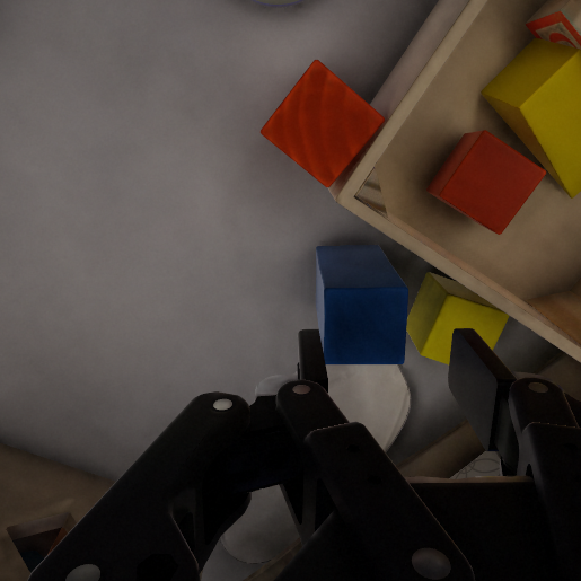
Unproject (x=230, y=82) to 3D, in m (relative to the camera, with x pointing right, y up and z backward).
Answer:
(-0.025, 0.086, -0.212)

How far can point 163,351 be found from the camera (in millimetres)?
252

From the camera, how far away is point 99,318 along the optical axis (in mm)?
246

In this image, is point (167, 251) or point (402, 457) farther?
point (402, 457)

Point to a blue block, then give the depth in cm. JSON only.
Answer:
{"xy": [359, 331], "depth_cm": 18.4}

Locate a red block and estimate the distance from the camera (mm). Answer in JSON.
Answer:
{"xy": [320, 141], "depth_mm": 163}

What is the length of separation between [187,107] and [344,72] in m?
0.07

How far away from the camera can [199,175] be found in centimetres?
22.5

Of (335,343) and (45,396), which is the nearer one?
(335,343)

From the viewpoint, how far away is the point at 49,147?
22.0 cm

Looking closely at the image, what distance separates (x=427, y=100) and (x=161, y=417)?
196 mm

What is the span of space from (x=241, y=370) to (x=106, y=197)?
102 millimetres

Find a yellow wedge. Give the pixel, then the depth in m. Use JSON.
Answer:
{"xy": [566, 105], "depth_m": 0.195}

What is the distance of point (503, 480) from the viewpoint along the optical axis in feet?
0.32

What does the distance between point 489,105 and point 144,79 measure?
0.14m

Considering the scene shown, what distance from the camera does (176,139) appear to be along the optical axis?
0.22 meters

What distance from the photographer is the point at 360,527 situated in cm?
7.8

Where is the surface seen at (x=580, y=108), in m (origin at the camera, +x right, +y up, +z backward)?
(0.114, 0.072, -0.198)

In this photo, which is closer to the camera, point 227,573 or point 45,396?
point 45,396

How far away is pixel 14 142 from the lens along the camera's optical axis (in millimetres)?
220
